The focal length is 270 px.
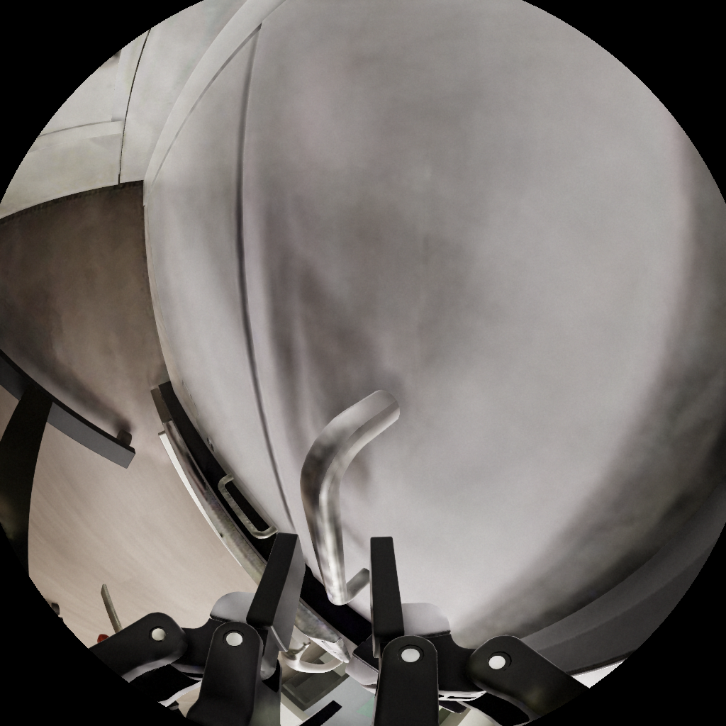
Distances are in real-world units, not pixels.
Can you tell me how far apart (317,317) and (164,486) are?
96.0cm

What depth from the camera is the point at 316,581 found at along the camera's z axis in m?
0.23

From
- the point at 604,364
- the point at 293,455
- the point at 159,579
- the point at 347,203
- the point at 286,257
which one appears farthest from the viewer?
the point at 159,579

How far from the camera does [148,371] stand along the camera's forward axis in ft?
1.89

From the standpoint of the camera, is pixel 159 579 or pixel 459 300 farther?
pixel 159 579

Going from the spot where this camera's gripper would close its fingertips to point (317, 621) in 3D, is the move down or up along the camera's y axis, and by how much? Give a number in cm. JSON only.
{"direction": "down", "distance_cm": 19.0}

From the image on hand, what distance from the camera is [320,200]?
6.4 centimetres

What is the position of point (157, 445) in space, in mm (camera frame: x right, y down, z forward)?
(-615, 248, 632)

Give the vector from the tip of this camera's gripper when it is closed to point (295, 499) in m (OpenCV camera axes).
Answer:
(-0.033, 0.019, 0.074)

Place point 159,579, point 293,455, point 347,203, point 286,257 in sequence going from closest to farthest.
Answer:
point 347,203 < point 286,257 < point 293,455 < point 159,579

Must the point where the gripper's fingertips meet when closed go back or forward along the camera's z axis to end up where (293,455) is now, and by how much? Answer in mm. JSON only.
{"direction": "forward", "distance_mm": 48}

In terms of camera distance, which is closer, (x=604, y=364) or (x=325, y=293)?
(x=604, y=364)

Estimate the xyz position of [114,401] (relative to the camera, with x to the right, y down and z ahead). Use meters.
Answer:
(-0.658, 0.102, 0.507)

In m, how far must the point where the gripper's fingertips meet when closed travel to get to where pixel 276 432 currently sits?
0.07

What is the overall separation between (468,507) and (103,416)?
33.08 inches

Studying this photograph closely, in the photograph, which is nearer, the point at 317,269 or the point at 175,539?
the point at 317,269

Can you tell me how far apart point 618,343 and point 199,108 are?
0.25 meters

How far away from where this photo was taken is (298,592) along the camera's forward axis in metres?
0.07

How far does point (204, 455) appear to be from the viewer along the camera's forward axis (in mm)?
389

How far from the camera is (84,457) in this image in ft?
1.44

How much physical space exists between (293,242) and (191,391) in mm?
331

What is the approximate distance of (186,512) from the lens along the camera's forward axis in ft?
2.43

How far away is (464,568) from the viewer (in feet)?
0.24

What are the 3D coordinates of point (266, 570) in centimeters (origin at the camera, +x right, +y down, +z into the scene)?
(-2.7, 5.9, 5.9)

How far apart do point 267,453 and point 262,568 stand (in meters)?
0.19

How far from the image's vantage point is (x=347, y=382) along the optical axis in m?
0.08

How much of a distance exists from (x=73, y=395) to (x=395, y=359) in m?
0.82
